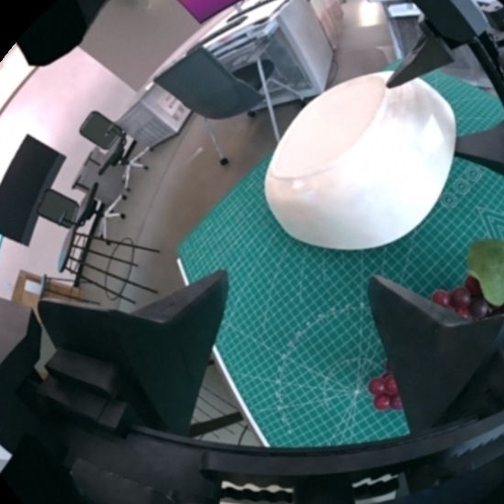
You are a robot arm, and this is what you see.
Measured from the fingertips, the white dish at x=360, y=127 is 14.6 cm away.
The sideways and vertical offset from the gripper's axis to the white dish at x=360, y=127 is 5.6 cm to the right and 8.6 cm up.
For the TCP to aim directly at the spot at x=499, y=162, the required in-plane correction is 15.8 cm to the right and 7.5 cm up.
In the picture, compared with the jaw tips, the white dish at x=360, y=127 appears higher.
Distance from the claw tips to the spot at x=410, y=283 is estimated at 17.1 cm.
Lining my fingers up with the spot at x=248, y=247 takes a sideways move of 5.7 cm to the left.
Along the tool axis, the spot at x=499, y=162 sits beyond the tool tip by 4.5 cm.
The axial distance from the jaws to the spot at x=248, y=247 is 22.2 cm.
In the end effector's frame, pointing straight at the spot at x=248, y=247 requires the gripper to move down.
